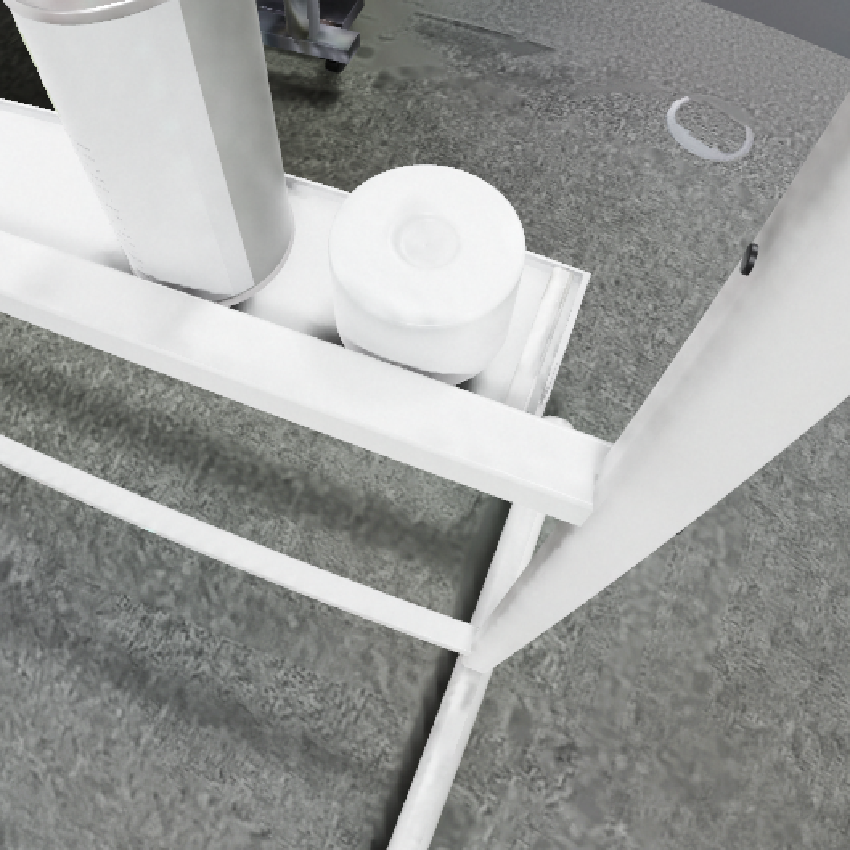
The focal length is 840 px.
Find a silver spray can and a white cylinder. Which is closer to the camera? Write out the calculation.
Silver spray can: at (148, 93), depth ≈ 19.3 cm
White cylinder: at (452, 267), depth ≈ 25.6 cm
Comparison: 19.3 < 25.6
Answer: silver spray can
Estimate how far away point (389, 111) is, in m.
1.152
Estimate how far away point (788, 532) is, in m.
0.966
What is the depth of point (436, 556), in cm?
93.8
